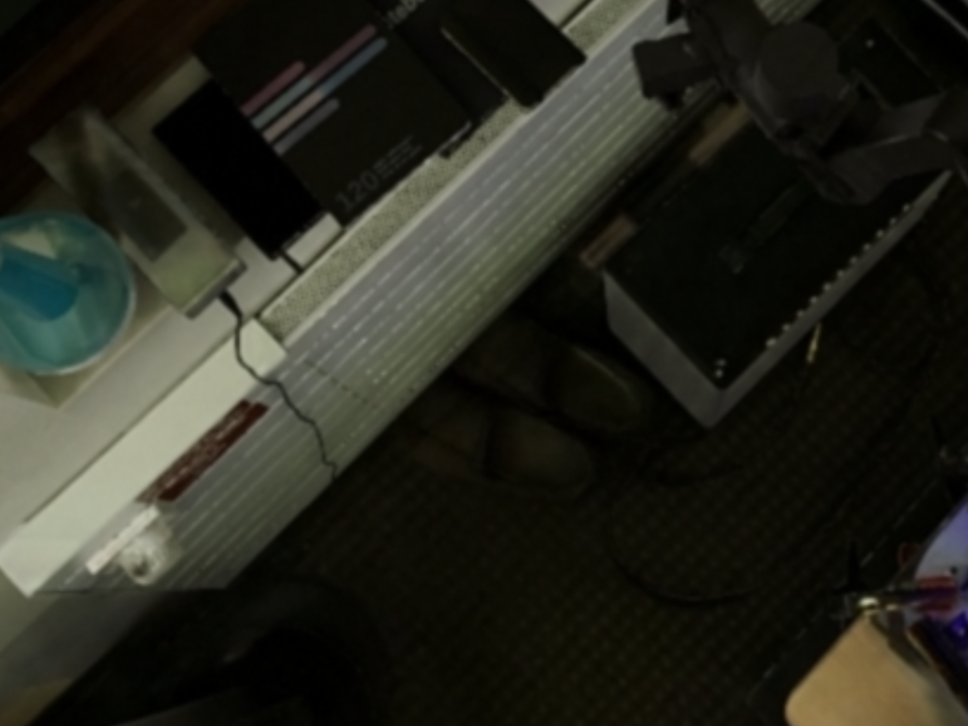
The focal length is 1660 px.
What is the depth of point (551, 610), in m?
2.32
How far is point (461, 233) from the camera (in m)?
1.68
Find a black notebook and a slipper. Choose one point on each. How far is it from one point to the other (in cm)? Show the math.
Black notebook: at (297, 39), depth ≈ 132.8 cm
Slipper: at (501, 421), depth ≈ 231.4 cm
Gap in the image plane ≈ 43.1 cm
Depth gap = 231.4 − 132.8 = 98.6 cm
Distance = √(gap in the image plane² + depth gap²) = √(43.1² + 98.6²) = 107.6 cm
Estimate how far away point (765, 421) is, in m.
2.39
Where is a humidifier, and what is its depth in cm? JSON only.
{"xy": [41, 264], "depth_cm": 114.5}
